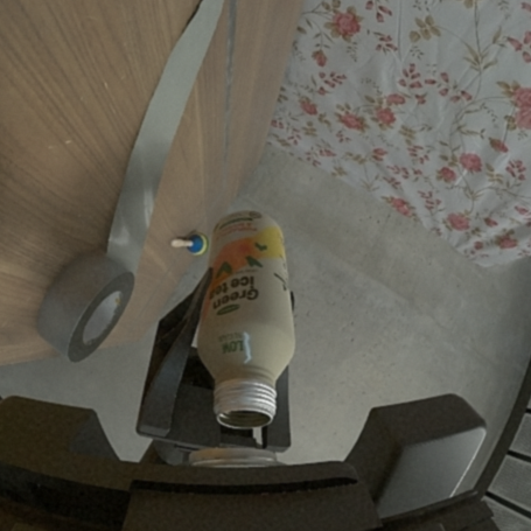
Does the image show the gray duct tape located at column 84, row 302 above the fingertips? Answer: Yes.
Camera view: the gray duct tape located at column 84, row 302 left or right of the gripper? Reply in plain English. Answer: Left, no doubt.
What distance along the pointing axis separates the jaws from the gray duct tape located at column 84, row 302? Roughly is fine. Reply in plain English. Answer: That'd be 18 centimeters.
